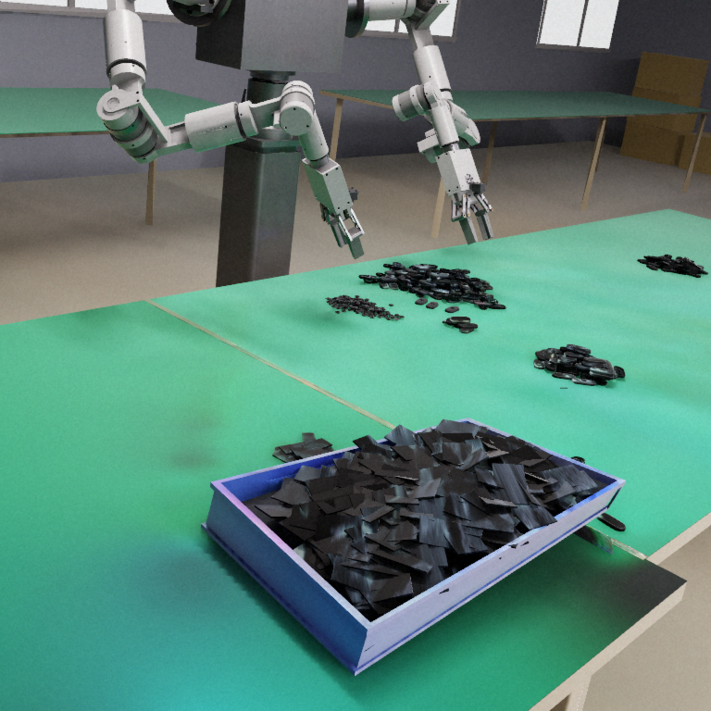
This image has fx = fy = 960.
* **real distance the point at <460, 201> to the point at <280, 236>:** 0.49 m
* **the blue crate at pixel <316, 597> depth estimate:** 1.02 m
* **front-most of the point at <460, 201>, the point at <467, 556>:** the point at <467, 556>
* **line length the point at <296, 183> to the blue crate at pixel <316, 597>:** 1.52 m
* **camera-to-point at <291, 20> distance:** 2.18 m
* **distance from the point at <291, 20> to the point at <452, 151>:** 0.47 m
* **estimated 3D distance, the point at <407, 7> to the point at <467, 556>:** 1.72 m
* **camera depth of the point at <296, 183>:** 2.37 m
